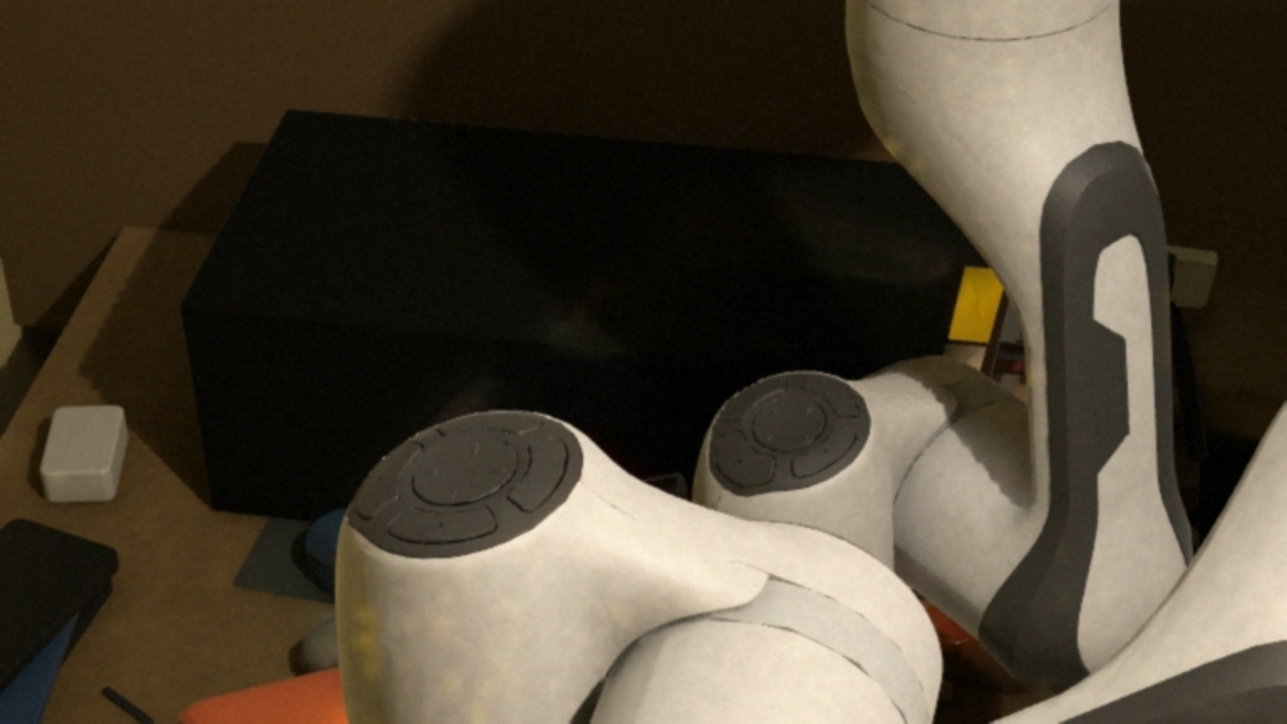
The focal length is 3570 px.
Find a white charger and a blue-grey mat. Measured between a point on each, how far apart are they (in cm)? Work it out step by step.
White charger: pixel (77, 473), depth ≈ 196.8 cm
Blue-grey mat: pixel (280, 563), depth ≈ 193.0 cm
Difference in the image plane ≈ 12.5 cm
Depth difference = 196.8 − 193.0 = 3.8 cm
Distance = √(difference in the image plane² + depth difference²) = √(12.5² + 3.8²) = 13.1 cm
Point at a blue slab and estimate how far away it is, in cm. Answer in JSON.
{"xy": [15, 698], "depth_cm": 183.2}
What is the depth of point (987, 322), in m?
1.833
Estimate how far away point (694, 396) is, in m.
1.838
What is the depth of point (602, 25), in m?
2.023
